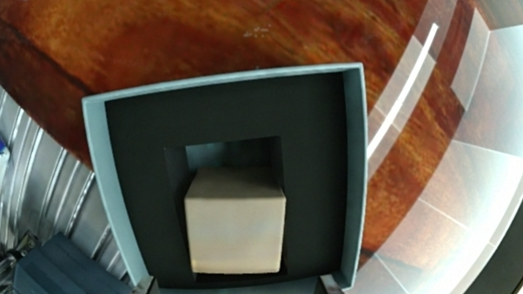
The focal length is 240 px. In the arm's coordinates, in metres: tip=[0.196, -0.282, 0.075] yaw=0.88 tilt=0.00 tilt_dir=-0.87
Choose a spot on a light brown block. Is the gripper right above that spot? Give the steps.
Light brown block: at (221, 242)
Where the gripper would land: (236, 246)
Gap right in the image ≈ -0.008 m
Gap up in the image ≈ 0.004 m
Image right, in the arm's axes = (cos(yaw), sin(yaw)) = (cos(0.88), sin(0.88)) = (0.637, 0.771)
Image up, in the arm's axes = (-sin(yaw), cos(yaw)) = (-0.771, 0.637)
Move = gap right × image right + gap up × image up = -0.008 × (0.637, 0.771) + 0.004 × (-0.771, 0.637) = (-0.008, -0.004) m
Goal = tip + move = (0.196, -0.282) + (-0.008, -0.004) = (0.188, -0.286) m
Distance to move = √((-0.008)² + (-0.004)²) = 0.009 m
Lined up (within 0.02 m)? 0.009 < 0.02, so yes
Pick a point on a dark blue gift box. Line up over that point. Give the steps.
Dark blue gift box: at (66, 260)
Where the gripper would land: (236, 246)
Gap right in the image ≈ -0.176 m
Gap up in the image ≈ -0.074 m
Image right, in the arm's axes = (cos(yaw), sin(yaw)) = (cos(0.88), sin(0.88)) = (0.637, 0.771)
Image up, in the arm's axes = (-sin(yaw), cos(yaw)) = (-0.771, 0.637)
Move = gap right × image right + gap up × image up = -0.176 × (0.637, 0.771) + (-0.074) × (-0.771, 0.637) = (-0.055, -0.183) m
Goal = tip + move = (0.196, -0.282) + (-0.055, -0.183) = (0.141, -0.465) m
Distance to move = √((-0.055)² + (-0.183)²) = 0.191 m
Lined up to begin with (within 0.02 m)? 0.191 ≥ 0.02, so no
